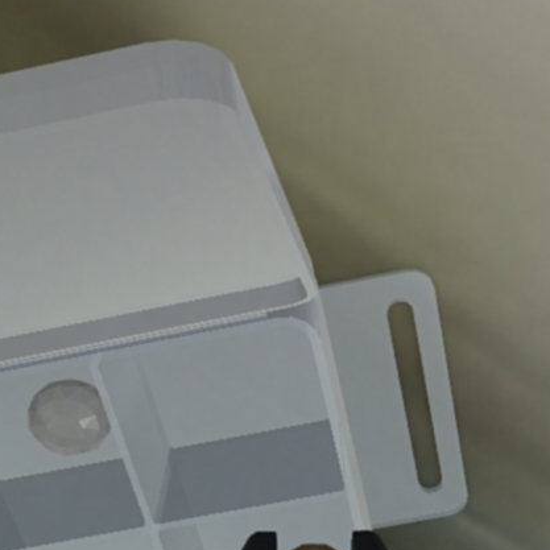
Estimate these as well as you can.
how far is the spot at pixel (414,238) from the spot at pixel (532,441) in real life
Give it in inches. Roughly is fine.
Roughly 2 in.
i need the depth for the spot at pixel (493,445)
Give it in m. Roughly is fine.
Maybe 0.15 m.
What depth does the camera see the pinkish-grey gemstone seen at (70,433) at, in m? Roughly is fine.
0.14 m or so.
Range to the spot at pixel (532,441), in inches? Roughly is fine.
The depth is 6 in.
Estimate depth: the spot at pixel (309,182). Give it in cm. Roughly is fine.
It's about 13 cm away.
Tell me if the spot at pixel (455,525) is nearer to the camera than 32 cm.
Yes.
